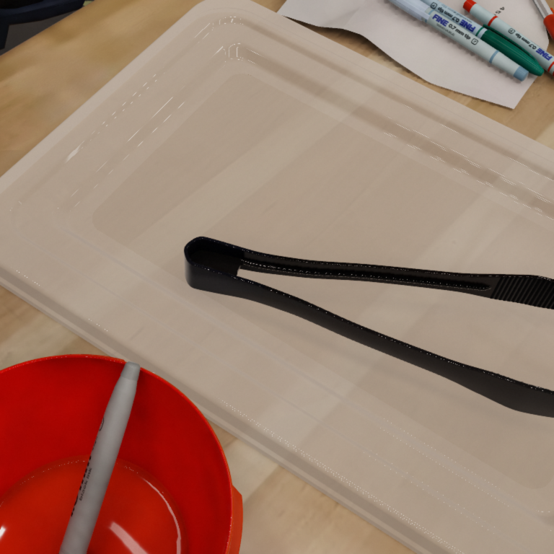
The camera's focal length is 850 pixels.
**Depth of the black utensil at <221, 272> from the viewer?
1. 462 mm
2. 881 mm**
1

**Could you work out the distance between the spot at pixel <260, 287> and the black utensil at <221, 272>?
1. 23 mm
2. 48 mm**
1

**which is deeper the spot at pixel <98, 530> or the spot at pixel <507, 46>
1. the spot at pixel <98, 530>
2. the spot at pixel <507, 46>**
2

